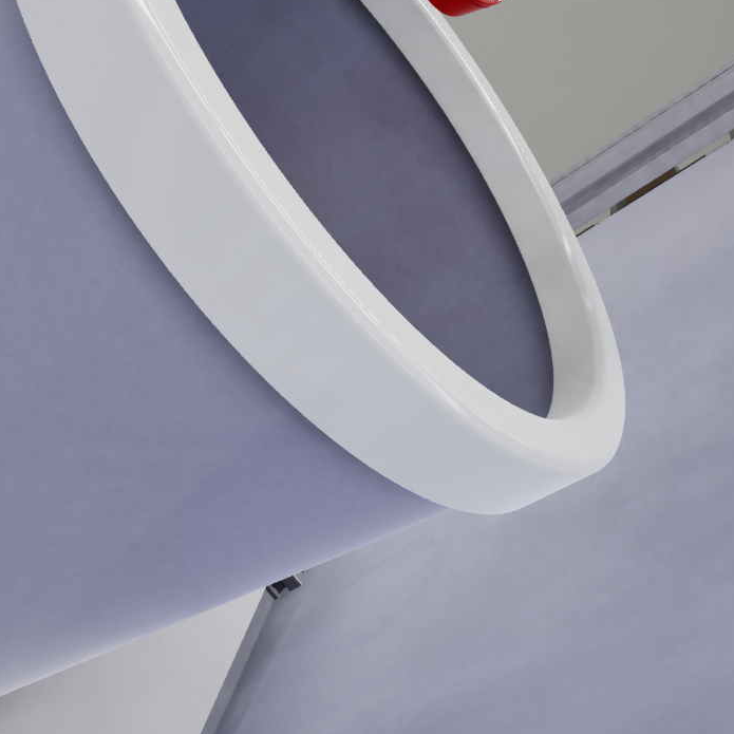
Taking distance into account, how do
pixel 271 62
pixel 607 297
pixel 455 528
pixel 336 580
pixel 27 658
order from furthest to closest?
pixel 607 297 > pixel 336 580 > pixel 455 528 > pixel 271 62 > pixel 27 658

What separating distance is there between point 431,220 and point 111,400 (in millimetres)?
222

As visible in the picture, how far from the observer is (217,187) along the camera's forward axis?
0.751 feet

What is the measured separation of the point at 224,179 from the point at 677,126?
2.403 ft

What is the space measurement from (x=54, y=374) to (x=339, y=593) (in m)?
0.414

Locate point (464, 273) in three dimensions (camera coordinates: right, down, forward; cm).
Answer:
(4.0, -3.8, 45.2)

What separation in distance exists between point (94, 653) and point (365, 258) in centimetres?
19.6

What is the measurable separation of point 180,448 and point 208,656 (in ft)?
1.087

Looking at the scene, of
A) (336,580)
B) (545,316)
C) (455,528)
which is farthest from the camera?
(336,580)

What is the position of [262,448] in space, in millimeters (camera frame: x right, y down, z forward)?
(-26, 20, 274)

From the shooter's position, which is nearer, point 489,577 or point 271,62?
point 271,62

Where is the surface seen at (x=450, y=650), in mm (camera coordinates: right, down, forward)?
(39, 133, 521)

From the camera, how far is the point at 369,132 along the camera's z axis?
1.525 ft

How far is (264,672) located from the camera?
63.5 centimetres

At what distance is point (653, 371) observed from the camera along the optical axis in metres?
0.631

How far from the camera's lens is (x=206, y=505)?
0.959 feet

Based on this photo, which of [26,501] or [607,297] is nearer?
[26,501]

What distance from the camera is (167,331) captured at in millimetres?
256

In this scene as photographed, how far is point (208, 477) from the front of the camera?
0.931ft

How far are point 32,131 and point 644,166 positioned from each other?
72.9 cm

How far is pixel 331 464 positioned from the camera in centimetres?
27.9

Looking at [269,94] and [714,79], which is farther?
[714,79]

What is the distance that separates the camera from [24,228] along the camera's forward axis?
0.260m
